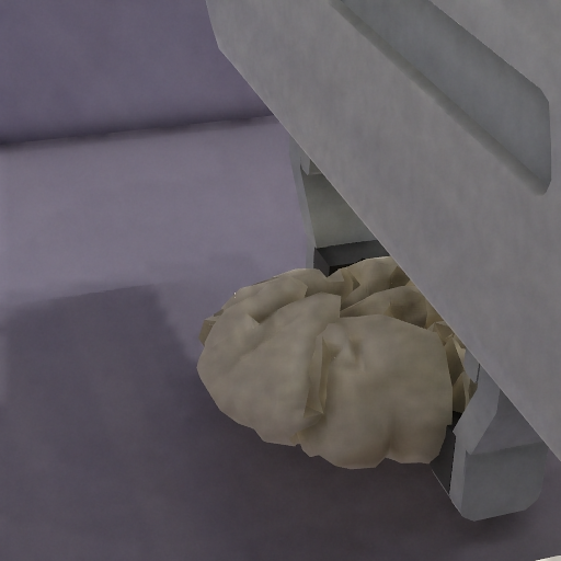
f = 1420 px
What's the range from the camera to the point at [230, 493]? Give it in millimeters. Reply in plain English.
Along the camera's viewing axis, the point at [230, 493] is 312 millimeters out.
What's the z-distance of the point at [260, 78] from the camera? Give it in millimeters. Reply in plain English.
Looking through the camera, the point at [260, 78] is about 324 millimeters away.
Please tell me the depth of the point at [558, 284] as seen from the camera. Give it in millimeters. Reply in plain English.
In this image, the depth of the point at [558, 284] is roughly 208 millimeters.
